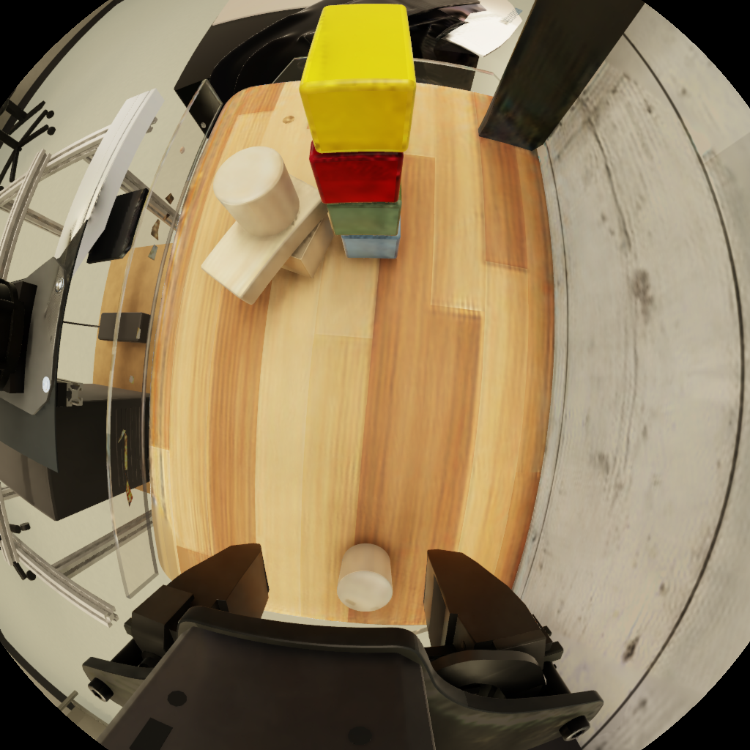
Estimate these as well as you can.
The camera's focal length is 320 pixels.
Sideways adjustment for the wooden cylinder at (366, 562), in centimetres?
right: 0.5 centimetres
Should the hand be moved left or right to match up with the wooden block at (317, 238)?
left
What's the tool-frame vertical offset between the gripper's line and the flat wooden block at (254, 257), in centimetres?
up: 11.7 centimetres
The point at (79, 560) — how much sideways and how much up or down to line up, in centimetres?
left: 37.2 centimetres / down: 16.9 centimetres
what depth is the wooden block at (317, 238) at
Answer in centimetres.
14.5 centimetres
How far does the TCP still need to travel forward to reach the level of the flat wooden block at (254, 257), in centimetres?
3.1 centimetres
How far is the flat wooden block at (254, 257) laterally from where the fingertips are, in centimetres?
left: 4.2 centimetres
